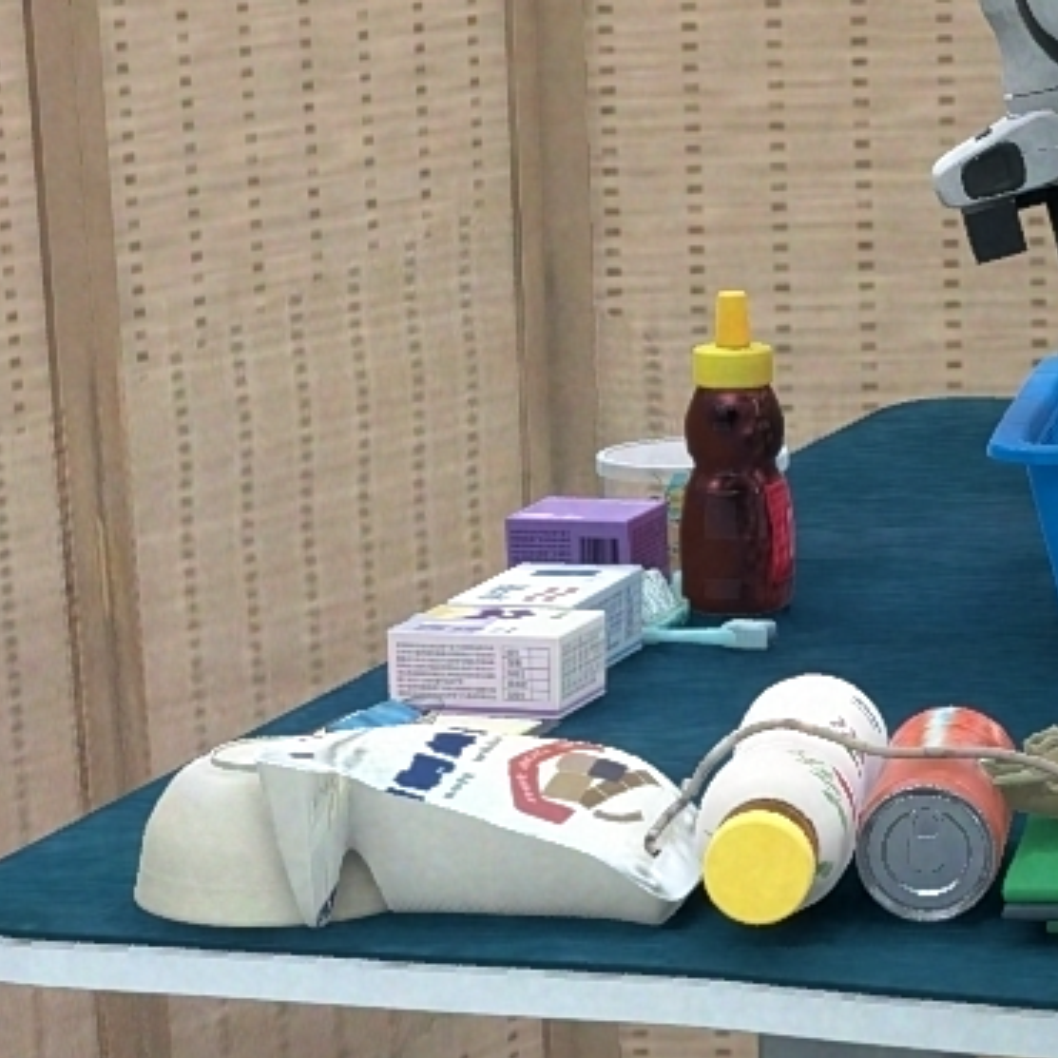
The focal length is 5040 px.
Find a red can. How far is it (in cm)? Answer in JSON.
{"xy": [908, 865], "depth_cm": 192.1}
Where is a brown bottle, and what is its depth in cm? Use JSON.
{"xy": [722, 437], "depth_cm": 253.2}
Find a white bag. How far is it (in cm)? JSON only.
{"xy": [340, 788], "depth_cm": 195.3}
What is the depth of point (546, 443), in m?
3.652
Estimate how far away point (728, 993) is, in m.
1.890
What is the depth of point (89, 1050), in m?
3.293
